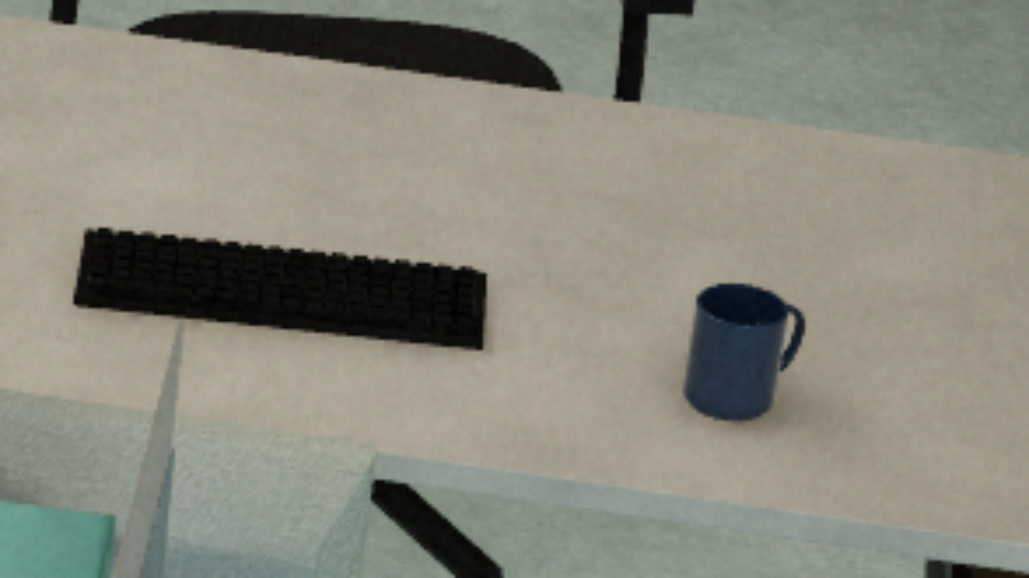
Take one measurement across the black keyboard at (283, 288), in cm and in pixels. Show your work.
Real span ≈ 35.7 cm
Edges: (81, 266), (485, 310)
Span in pixels = √((485 - 81)² + (310 - 266)²) = 406 px
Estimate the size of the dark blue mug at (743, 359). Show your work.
Real span ≈ 11.9 cm
Edges: (734, 419), (754, 288)
Span in pixels = √((754 - 734)² + (419 - 288)²) = 133 px
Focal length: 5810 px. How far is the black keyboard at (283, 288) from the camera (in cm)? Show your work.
Distance = focal length · real span / span in pixels = 5810 · 35.7 / 406 = 510.9 cm
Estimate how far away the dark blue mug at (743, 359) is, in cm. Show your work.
Distance = focal length · real span / span in pixels = 5810 · 11.9 / 133 = 519.8 cm
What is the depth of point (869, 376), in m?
5.087
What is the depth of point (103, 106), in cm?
542.6
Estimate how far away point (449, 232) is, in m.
5.260
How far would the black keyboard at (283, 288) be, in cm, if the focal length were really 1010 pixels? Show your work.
Distance = focal length · real span / span in pixels = 1010 · 35.7 / 406 = 88.8 cm
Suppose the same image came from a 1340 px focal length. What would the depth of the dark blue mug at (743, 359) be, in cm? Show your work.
Distance = focal length · real span / span in pixels = 1340 · 11.9 / 133 = 119.9 cm
